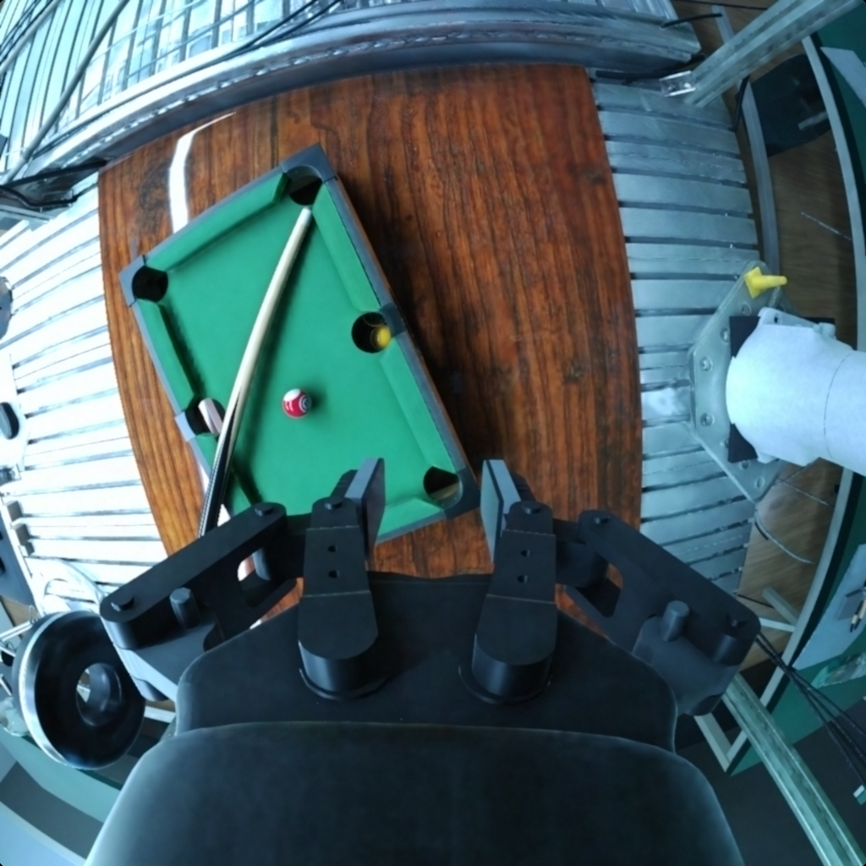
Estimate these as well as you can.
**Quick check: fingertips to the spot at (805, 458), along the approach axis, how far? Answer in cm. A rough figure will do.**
I'd say 16 centimeters.

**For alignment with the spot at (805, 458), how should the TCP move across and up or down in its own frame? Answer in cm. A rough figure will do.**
Move 39 centimeters right and 6 centimeters down.

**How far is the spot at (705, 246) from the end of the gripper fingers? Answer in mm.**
It measures 448 millimeters.

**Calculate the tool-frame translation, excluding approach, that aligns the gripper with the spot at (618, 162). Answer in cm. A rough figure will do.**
You'd move 20 centimeters right and 24 centimeters up.

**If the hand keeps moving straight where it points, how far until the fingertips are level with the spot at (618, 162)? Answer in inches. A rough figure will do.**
About 11 inches, forward only.

